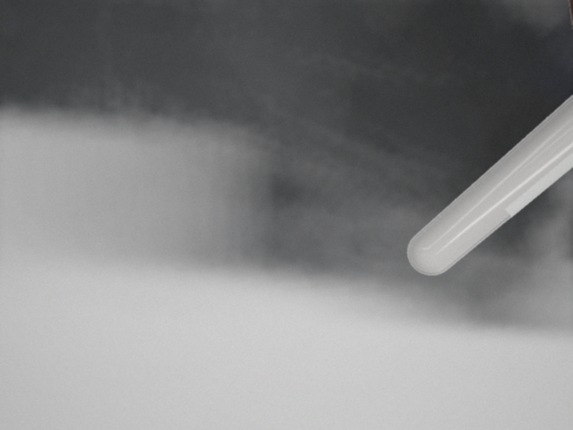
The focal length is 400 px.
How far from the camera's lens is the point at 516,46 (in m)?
0.121

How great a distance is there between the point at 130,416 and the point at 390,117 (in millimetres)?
152

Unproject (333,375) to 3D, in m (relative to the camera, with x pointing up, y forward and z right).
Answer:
(-0.062, 0.156, 0.018)

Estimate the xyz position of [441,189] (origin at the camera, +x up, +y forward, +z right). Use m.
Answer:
(0.008, 0.134, 0.052)

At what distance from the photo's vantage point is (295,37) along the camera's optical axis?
12.1 cm

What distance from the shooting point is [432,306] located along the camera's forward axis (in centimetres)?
14.7

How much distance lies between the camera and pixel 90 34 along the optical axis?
122mm

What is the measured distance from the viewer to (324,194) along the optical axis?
0.443ft

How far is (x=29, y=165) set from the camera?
13.4 centimetres

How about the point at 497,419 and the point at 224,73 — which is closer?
the point at 224,73

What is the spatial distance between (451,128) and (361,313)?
0.072 metres

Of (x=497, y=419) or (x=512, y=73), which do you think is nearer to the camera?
(x=512, y=73)

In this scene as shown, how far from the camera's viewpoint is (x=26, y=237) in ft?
0.464

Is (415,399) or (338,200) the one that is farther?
(415,399)

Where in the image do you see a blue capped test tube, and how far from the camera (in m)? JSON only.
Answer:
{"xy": [487, 194], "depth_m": 0.120}

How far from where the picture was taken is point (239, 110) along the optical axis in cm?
12.8

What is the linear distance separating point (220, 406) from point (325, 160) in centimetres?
10.6
